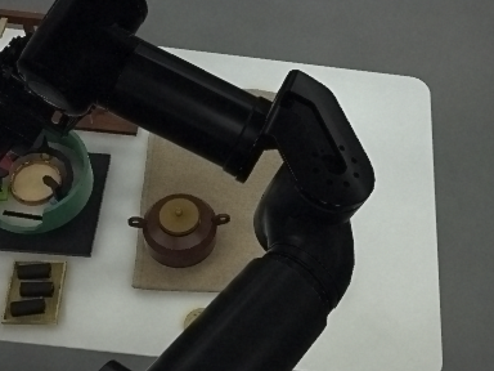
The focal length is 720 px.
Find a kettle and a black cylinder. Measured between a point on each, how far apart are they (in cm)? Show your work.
Kettle: pixel (170, 231), depth ≈ 108.2 cm
Black cylinder: pixel (41, 269), depth ≈ 108.9 cm
Difference across the image ≈ 20.5 cm
Depth difference = 108.9 - 108.2 = 0.7 cm
Distance = √(difference across the image² + depth difference²) = √(20.5² + 0.7²) = 20.5 cm
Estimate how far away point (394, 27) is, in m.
2.587
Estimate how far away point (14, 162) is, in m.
1.158
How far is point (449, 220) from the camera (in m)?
2.154
